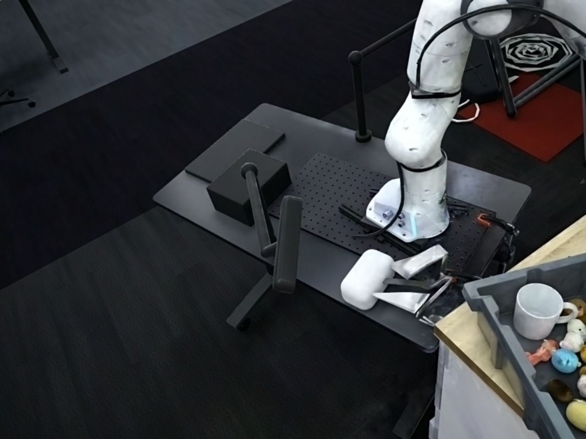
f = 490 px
I'd like the distance from the camera to the dark brown oval toy at (x=560, y=390).
A) 86.2 centimeters
B) 48.1 centimeters
Answer: A
checking depth order, the plush bear at (x=571, y=342) or the point at (x=175, y=285) nearer the camera?
A) the plush bear at (x=571, y=342)
B) the point at (x=175, y=285)
Answer: A
Who's closer to the camera, the white cup at (x=529, y=314) or the white rounded box at (x=373, y=266)?
A) the white cup
B) the white rounded box
Answer: A
What's the distance to the point at (x=288, y=171) from the camera position?
A) 282.8 centimeters
B) 153.8 centimeters
C) 83.6 centimeters
D) 520.0 centimeters
Answer: B
Depth comparison between the point at (x=523, y=318) and the point at (x=295, y=237): which is farther?
A) the point at (x=295, y=237)
B) the point at (x=523, y=318)
Answer: B
From where this photo was taken, how far away is the point at (x=230, y=212)?
A) 212.2 centimeters
B) 151.2 centimeters
Answer: B
